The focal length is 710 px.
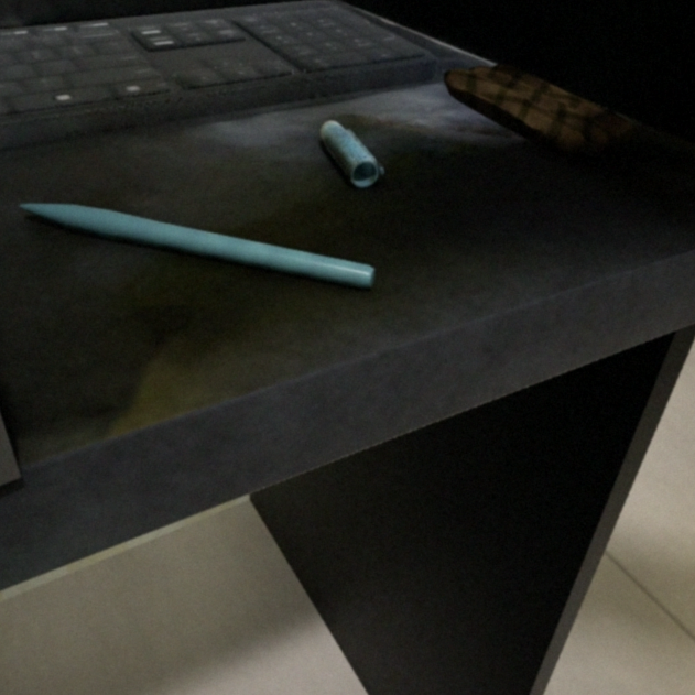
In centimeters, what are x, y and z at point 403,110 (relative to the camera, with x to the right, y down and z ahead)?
(2.9, -12.1, 35.9)

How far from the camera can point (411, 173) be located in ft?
0.978

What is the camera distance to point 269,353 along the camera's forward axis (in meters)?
0.198

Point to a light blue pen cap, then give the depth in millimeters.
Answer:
(362, 171), 292 millimeters

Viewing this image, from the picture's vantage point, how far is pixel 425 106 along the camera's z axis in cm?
36.5

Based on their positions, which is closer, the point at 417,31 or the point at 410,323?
the point at 410,323

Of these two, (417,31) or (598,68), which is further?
(417,31)

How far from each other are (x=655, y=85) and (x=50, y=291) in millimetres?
298

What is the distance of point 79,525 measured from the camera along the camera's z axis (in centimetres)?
18.0

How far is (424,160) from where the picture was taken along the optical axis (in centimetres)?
31.0

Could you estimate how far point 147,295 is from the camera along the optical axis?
217 mm

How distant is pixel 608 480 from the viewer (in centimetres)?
45.9

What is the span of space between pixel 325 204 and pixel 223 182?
0.045 m

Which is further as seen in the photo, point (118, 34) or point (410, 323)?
point (118, 34)

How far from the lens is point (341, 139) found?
0.967ft

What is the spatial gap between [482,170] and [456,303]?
106 millimetres

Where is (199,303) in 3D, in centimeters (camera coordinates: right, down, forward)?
(-4.5, -1.4, 21.5)

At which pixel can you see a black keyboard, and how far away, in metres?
[9,71], 0.333 metres

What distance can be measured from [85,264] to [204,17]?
264 millimetres
